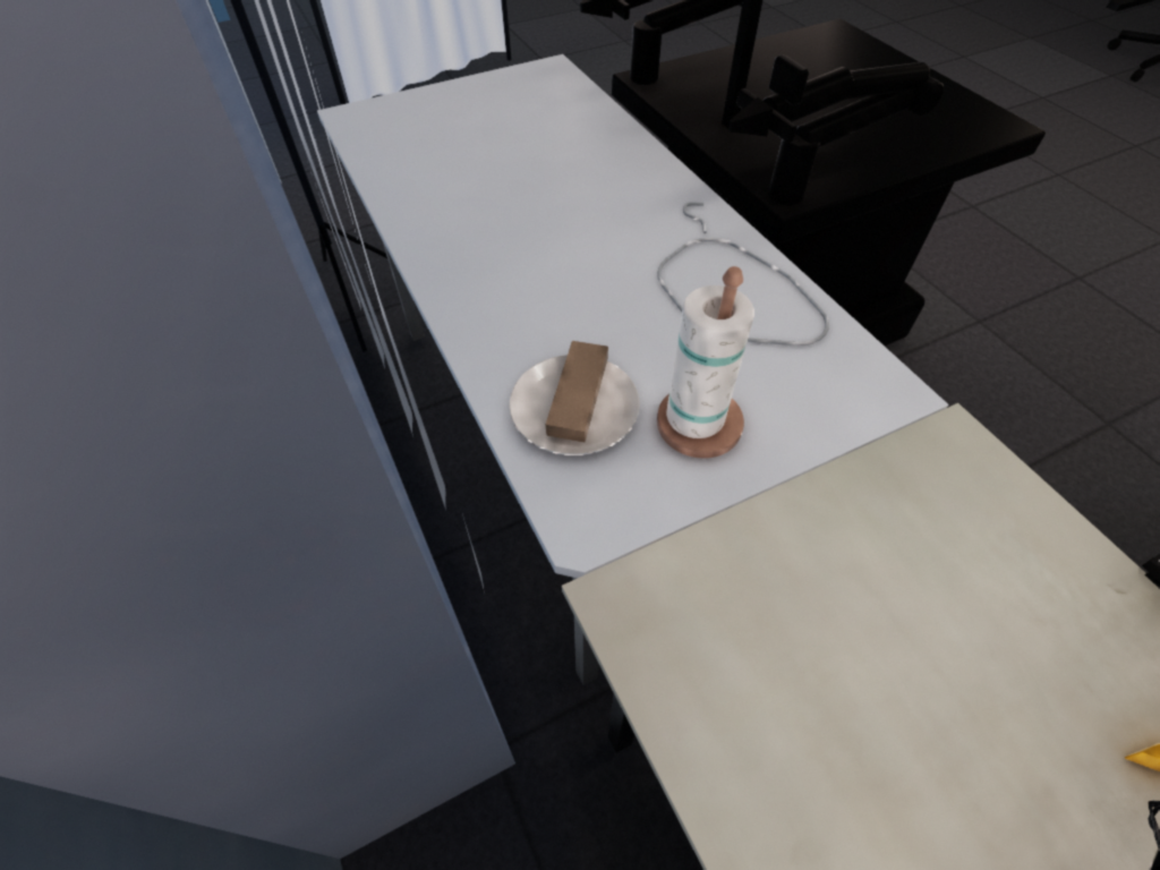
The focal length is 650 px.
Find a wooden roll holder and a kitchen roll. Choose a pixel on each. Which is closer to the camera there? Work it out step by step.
Wooden roll holder: at (728, 440), depth ≈ 96.2 cm
Kitchen roll: at (707, 350), depth ≈ 81.3 cm
Comparison: 81.3 < 96.2
Answer: kitchen roll
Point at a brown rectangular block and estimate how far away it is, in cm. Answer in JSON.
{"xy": [588, 359], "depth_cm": 101.9}
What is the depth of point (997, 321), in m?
2.22
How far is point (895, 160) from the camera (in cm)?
146.2
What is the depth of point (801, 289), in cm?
118.3
